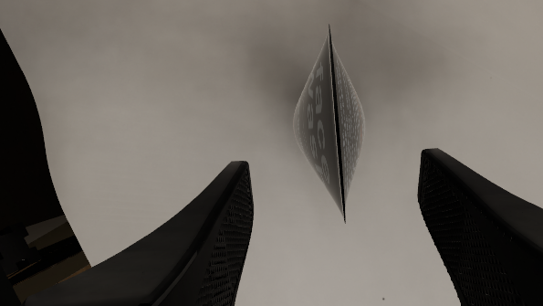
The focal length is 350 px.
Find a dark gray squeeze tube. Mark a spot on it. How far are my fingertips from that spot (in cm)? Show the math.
Where the fingertips would meet: pixel (335, 177), depth ≈ 12.1 cm
Dark gray squeeze tube: pixel (324, 122), depth ≈ 14.9 cm
Ahead = object depth - fingertip depth = 14.9 - 12.1 = 2.8 cm
Right of the fingertips ≈ -0.4 cm
Down from the fingertips ≈ -1.7 cm
Distance = √(ahead² + right² + down²) = √(2.8² + (-0.4)² + (-1.7)²) = 3.3 cm
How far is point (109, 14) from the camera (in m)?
0.265
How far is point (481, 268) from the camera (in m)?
0.080
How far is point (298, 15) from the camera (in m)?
0.268
